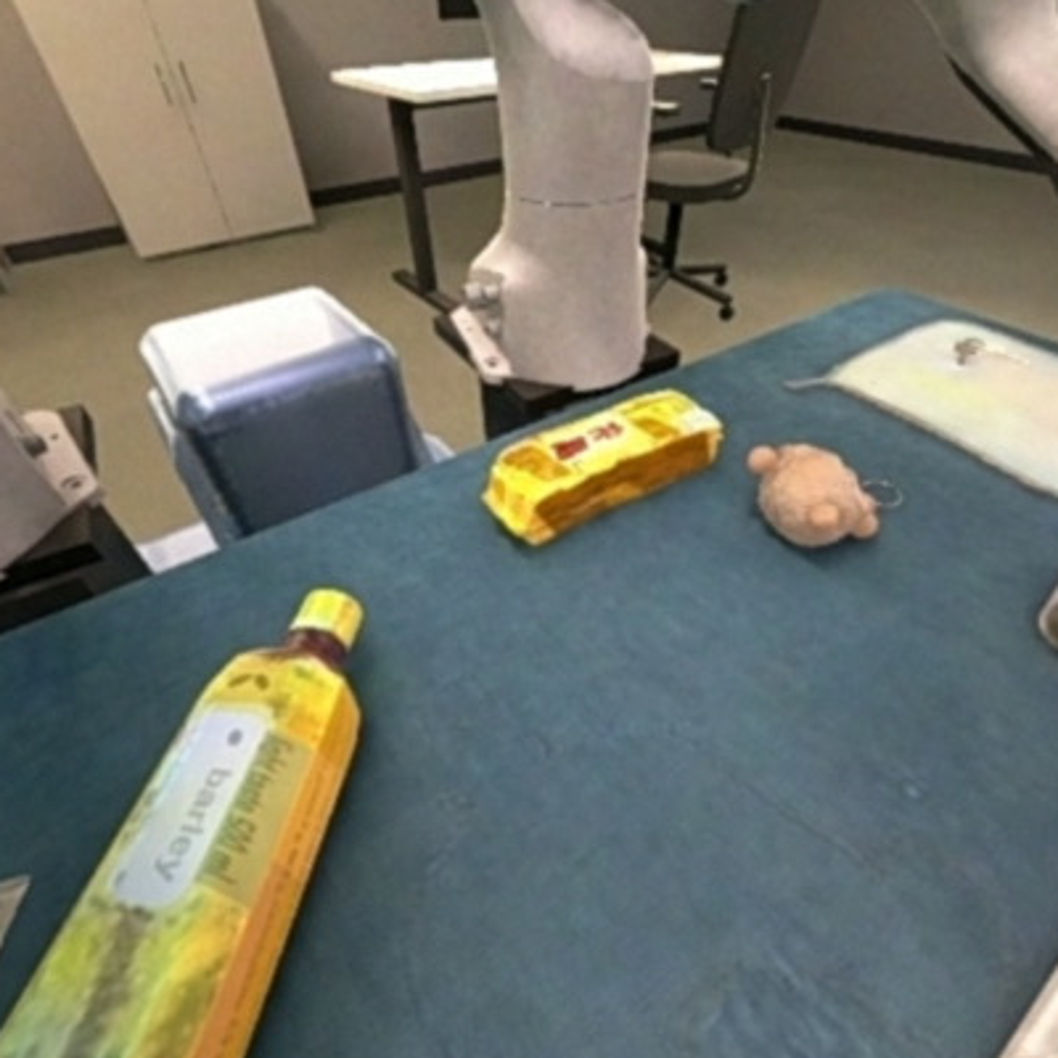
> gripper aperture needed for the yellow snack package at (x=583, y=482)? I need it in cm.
I'd say 6.5 cm.
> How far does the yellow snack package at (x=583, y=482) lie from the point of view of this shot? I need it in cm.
That's 36.9 cm.
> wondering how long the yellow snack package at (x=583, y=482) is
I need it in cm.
It's about 17.3 cm long.
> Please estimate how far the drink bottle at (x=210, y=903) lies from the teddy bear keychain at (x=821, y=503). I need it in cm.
Best guess: 35.1 cm.
